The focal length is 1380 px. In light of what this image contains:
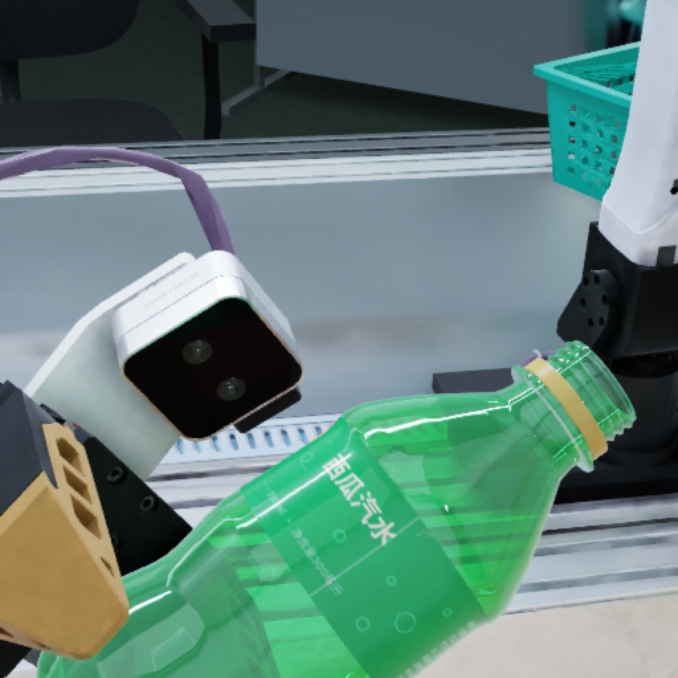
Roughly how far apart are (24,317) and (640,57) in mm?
492

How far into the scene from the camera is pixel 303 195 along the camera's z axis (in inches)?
48.04

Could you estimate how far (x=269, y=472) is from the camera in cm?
33.3

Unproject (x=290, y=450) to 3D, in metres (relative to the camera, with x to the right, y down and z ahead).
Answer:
(-0.030, 0.069, 0.855)

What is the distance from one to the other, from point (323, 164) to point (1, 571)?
101.1 centimetres

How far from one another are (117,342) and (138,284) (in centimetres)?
2.0

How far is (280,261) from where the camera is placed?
1.10 meters

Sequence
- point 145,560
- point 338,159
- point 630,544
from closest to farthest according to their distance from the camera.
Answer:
point 145,560 < point 630,544 < point 338,159

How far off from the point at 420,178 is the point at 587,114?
0.540ft

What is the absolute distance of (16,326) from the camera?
983mm

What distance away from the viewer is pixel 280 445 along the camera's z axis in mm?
860

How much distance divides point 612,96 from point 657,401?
17.15 inches

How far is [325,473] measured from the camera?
0.32 metres

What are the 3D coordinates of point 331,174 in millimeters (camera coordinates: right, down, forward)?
(-7, -151, 1268)

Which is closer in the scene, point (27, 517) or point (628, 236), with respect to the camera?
point (27, 517)

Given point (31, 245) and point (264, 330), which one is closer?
point (264, 330)

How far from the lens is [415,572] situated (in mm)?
309

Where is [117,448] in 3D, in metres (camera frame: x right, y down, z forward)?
(-0.067, 0.033, 0.418)

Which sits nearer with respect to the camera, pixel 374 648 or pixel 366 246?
pixel 374 648

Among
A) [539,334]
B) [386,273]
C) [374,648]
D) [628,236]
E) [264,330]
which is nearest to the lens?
[374,648]

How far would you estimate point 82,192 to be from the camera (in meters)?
1.21

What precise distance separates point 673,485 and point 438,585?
1.814 feet

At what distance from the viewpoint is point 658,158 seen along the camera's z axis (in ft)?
2.33
